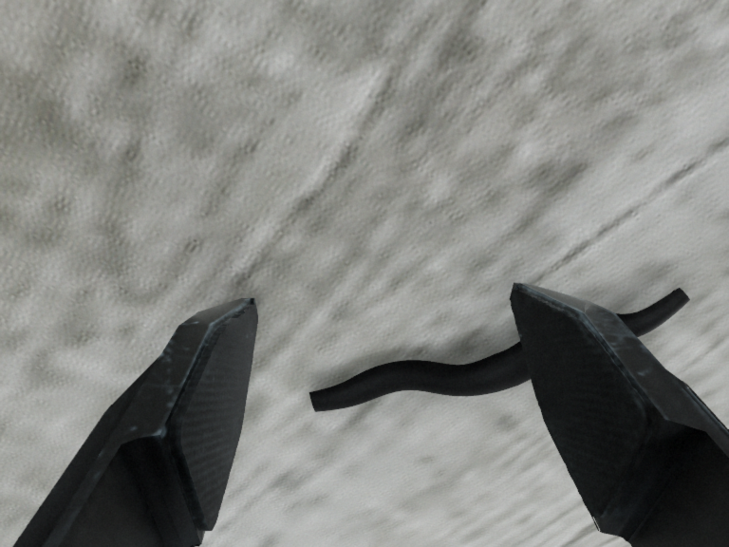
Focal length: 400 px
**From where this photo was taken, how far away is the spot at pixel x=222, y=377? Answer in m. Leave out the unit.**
0.07

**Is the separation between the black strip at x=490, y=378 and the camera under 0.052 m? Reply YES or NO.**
NO

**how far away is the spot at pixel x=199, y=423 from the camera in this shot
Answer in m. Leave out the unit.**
0.06

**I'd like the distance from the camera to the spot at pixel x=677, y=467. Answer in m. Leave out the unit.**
0.06

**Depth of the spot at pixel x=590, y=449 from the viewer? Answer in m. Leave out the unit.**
0.07

